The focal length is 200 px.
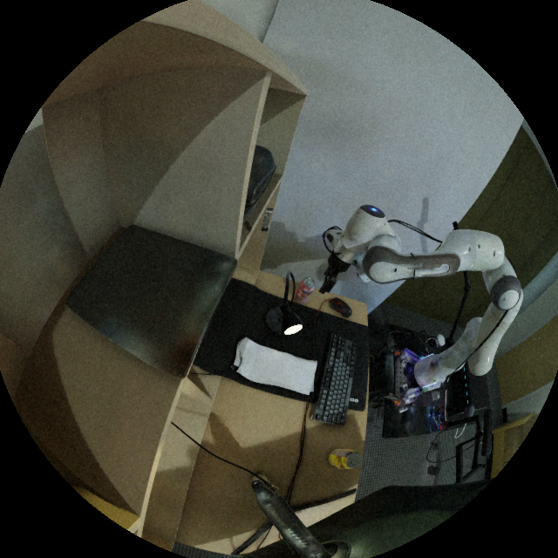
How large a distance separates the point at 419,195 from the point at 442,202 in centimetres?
16.0

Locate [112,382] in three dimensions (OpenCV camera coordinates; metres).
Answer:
(-0.190, 0.118, 0.153)

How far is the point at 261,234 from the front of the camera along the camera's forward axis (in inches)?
29.75

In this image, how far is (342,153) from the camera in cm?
78.1

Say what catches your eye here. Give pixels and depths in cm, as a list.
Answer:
- black desk lamp [289, 322]: 27.4 cm
- white folded sheet [266, 363]: 67.2 cm
- yellow soda can [337, 456]: 45.9 cm
- pink soda can [307, 286]: 80.4 cm

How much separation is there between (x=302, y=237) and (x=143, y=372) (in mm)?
1106

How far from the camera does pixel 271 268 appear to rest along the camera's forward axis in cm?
141.5

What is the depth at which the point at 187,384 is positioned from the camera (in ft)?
0.680

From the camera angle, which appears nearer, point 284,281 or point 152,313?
point 152,313

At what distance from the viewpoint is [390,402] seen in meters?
0.691

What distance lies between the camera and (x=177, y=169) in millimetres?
202

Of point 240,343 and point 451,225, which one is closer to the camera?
point 240,343

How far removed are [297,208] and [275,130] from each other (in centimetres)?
59.9

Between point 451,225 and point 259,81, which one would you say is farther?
point 451,225

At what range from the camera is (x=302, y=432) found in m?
0.551

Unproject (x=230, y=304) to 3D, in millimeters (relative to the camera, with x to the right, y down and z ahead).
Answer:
(-189, 101, 772)

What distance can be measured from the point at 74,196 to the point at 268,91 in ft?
1.665

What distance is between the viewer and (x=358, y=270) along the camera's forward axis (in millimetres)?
591
